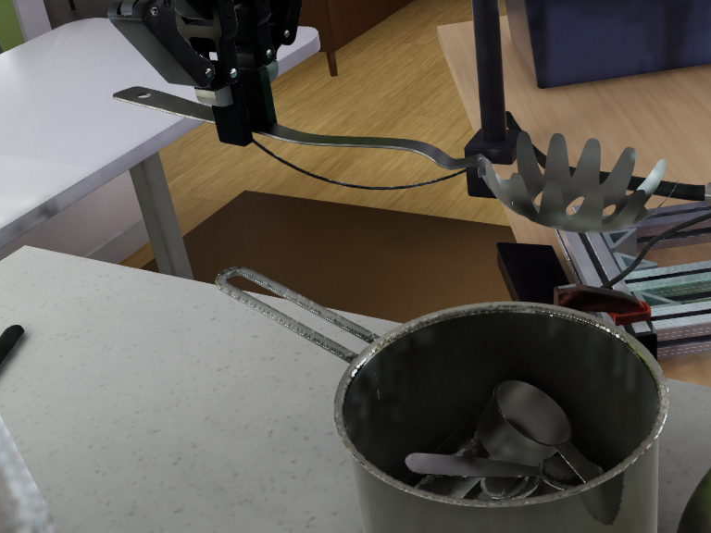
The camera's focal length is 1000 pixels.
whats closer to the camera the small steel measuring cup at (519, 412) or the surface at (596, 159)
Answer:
the surface at (596, 159)
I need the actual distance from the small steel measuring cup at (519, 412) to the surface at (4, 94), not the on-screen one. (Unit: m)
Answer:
1.697 m
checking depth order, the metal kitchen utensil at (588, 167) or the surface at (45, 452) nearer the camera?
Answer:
the metal kitchen utensil at (588, 167)
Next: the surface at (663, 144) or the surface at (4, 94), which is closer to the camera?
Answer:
the surface at (663, 144)
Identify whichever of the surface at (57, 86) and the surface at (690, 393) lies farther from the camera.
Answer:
the surface at (57, 86)
